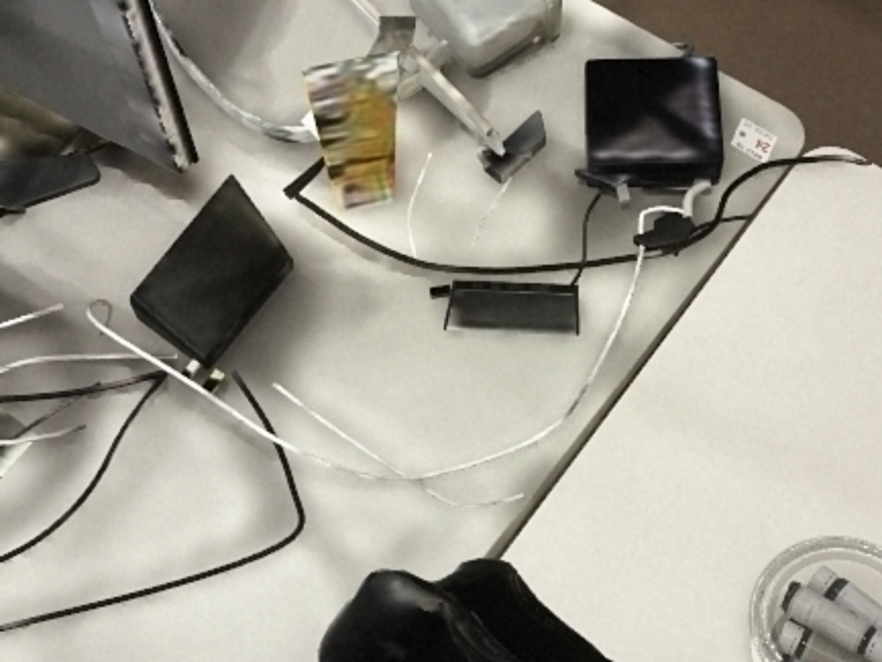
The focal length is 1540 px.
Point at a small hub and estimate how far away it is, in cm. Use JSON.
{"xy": [546, 304], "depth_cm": 121.3}
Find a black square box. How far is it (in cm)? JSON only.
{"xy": [679, 106], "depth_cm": 129.4}
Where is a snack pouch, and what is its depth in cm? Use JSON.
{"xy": [361, 119], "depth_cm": 120.2}
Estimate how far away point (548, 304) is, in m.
1.213
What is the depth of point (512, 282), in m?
1.262
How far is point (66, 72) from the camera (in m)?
1.142
